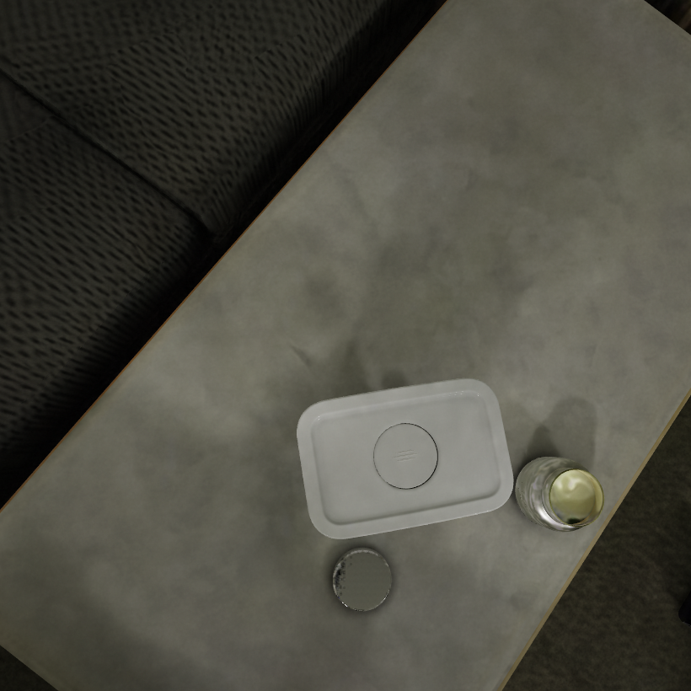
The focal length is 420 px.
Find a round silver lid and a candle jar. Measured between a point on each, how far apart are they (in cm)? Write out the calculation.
Round silver lid: pixel (356, 591), depth ≈ 45.3 cm
Candle jar: pixel (543, 498), depth ≈ 44.1 cm
Gap in the image plane ≈ 22.1 cm
Depth gap = 45.3 - 44.1 = 1.2 cm
Straight-line distance = sqrt(gap in the image plane^2 + depth gap^2) = sqrt(22.1^2 + 1.2^2) = 22.1 cm
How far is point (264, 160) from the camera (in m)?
0.61
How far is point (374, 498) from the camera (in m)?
0.32
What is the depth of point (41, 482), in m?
0.46
